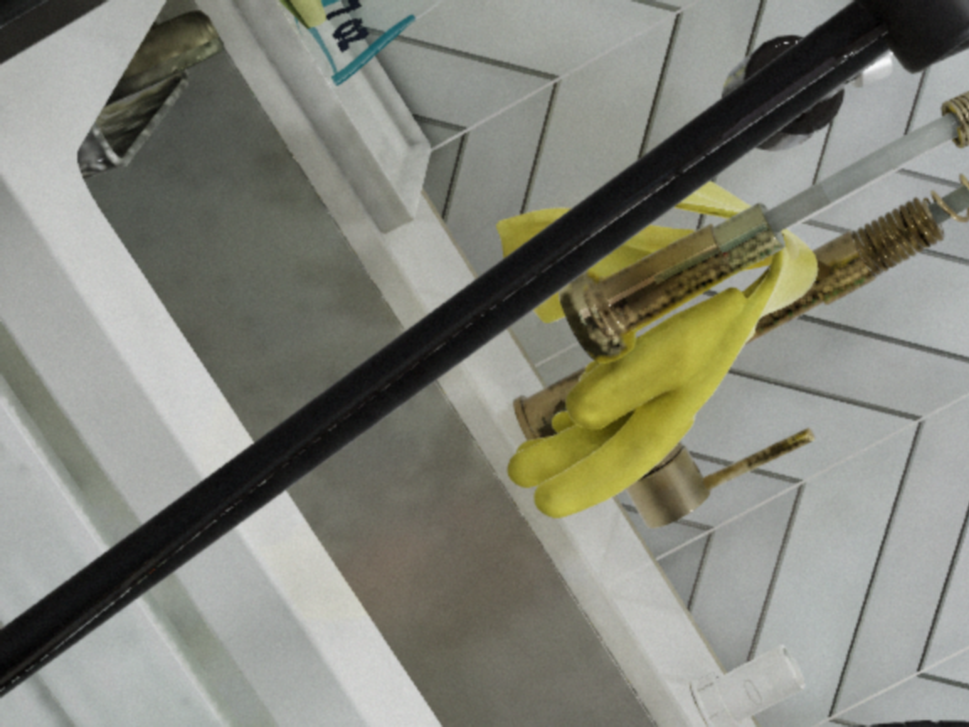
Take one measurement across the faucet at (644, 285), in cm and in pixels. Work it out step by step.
True size ≈ 12.1 cm
Endpoints: (573, 334), (765, 205)
Size in the image = √((765 - 573)² + (334 - 205)²) = 231 px
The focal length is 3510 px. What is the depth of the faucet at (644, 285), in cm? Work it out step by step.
Distance from the camera = focal length · true size / size in the image = 3510 · 12.1 / 231 = 183.9 cm
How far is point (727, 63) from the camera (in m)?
2.088
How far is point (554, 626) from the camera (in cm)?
205.5
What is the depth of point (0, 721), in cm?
155.2
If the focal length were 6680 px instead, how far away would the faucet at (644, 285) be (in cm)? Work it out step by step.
Distance from the camera = focal length · true size / size in the image = 6680 · 12.1 / 231 = 349.9 cm
